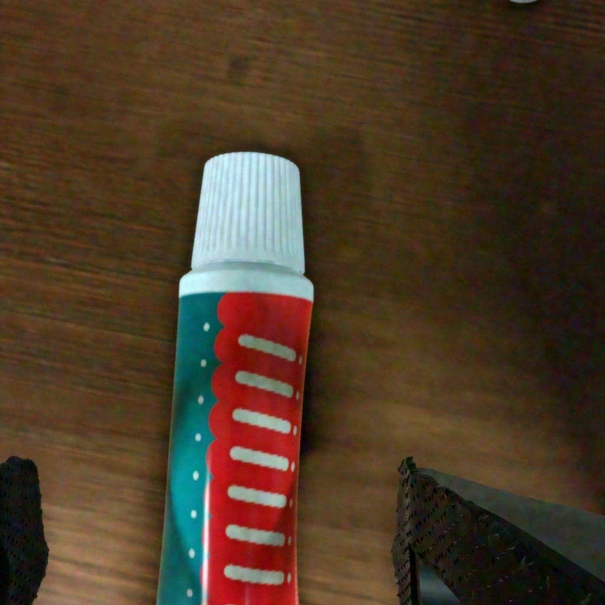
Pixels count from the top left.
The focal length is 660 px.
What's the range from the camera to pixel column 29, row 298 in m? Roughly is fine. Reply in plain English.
The depth is 0.11 metres.
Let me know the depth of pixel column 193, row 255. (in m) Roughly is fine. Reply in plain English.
Somewhere near 0.10 metres.
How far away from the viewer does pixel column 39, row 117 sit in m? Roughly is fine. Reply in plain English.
I'd estimate 0.12 metres.
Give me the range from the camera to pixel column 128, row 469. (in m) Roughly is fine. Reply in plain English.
That's 0.11 metres.
